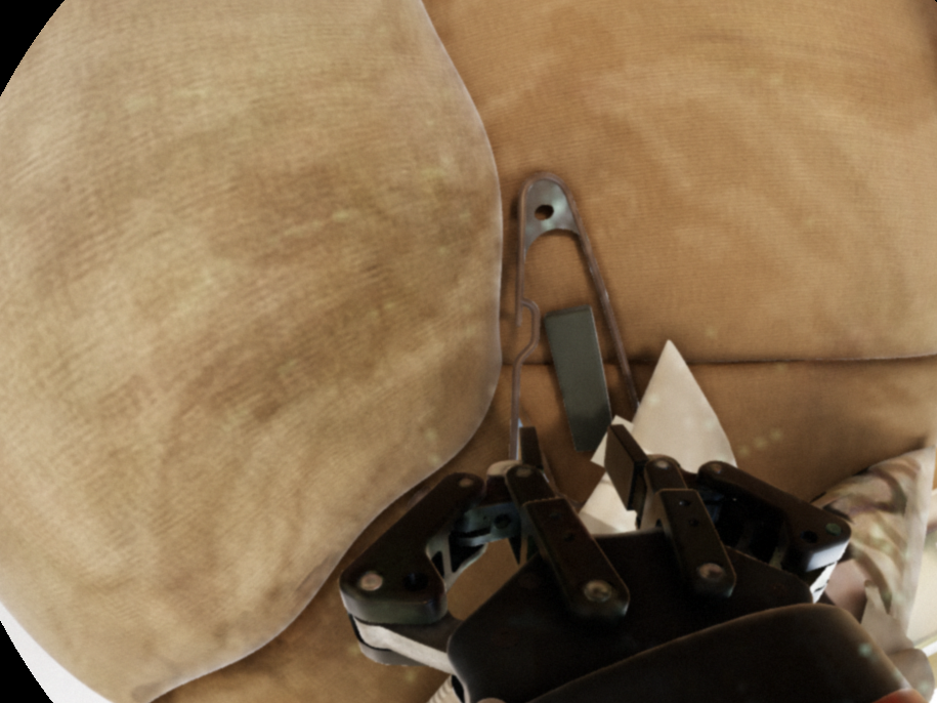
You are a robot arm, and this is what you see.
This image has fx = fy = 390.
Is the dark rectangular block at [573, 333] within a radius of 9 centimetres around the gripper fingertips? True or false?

false

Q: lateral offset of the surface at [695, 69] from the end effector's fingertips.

right by 11.0 centimetres

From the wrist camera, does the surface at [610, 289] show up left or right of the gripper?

right

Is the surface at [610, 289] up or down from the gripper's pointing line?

up

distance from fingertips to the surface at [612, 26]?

28.3 centimetres

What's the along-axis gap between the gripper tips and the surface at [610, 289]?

17.2 centimetres

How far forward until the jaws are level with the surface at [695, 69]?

8.7 centimetres

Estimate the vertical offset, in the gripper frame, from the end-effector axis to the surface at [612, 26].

up by 26.2 centimetres

